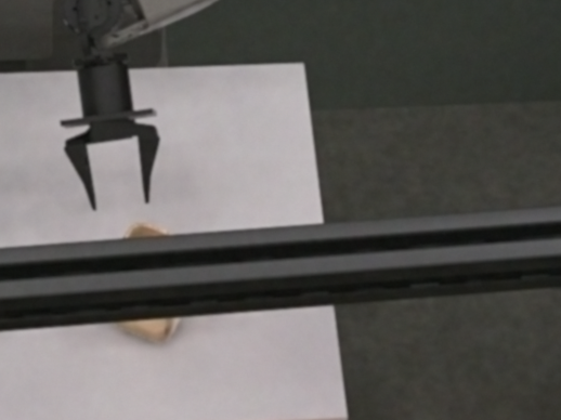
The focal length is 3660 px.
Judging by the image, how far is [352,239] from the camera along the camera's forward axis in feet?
8.23

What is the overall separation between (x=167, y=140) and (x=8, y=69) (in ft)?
1.22

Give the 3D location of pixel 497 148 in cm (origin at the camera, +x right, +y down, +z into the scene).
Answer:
(30.4, -8.6, 513.9)

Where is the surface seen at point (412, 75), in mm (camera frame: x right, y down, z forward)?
(187, -191, 5201)

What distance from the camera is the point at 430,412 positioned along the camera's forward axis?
4893 mm

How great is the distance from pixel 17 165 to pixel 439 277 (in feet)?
5.82

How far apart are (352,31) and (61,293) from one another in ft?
9.18

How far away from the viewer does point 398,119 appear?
5.16 meters

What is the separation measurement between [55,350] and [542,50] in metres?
1.34

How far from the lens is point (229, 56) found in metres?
5.20

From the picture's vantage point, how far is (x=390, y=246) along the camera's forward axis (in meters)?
2.52

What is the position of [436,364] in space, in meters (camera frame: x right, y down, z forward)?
(0.211, 0.208, 4.936)

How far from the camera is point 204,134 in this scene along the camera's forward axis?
168.90 inches

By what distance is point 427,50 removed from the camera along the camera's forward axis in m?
5.23

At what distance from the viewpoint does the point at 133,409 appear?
4077mm

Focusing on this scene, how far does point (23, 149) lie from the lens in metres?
4.26

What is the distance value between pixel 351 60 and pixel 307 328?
3.663ft
